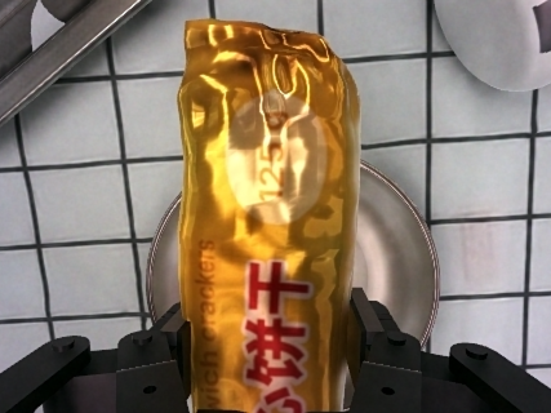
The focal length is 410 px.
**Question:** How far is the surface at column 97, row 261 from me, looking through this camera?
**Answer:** The camera is 196 mm from the surface at column 97, row 261.

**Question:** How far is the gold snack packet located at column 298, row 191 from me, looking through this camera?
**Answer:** The camera is 105 mm from the gold snack packet located at column 298, row 191.

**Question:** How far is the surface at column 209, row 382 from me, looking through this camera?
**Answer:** The camera is 118 mm from the surface at column 209, row 382.

